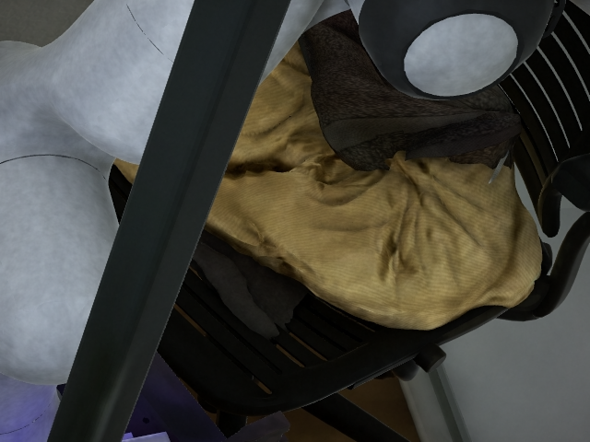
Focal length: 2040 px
Would the surface at x=368, y=62 be farther from the viewpoint than the surface at x=153, y=238?
A. Yes
B. No
=> A
Identify whichever of the surface at x=231, y=135 and the surface at x=454, y=197 lies farther from the camera.
A. the surface at x=231, y=135
B. the surface at x=454, y=197
=> B
How far does the camera sit from the surface at x=319, y=51?
A. 2.10 meters
B. 21.06 meters
C. 4.53 meters
D. 9.77 meters
=> A
What's the as-the-crow-flies distance from the surface at x=153, y=238 to the surface at x=368, y=62?
A. 0.63 meters
B. 0.31 meters
C. 2.57 meters
D. 1.27 meters
=> D
How far off is the surface at x=458, y=160 from whoever took this picture?
A. 6.98 meters
B. 3.84 meters
C. 1.17 meters
D. 2.12 meters
=> D
If I'm looking through this camera, how far away is the surface at x=147, y=352?
A. 0.90 meters
B. 0.57 meters
=> A
How long would a straight line from the surface at x=147, y=352 to the surface at x=231, y=135 be?
A. 0.26 meters
B. 0.15 meters
=> B
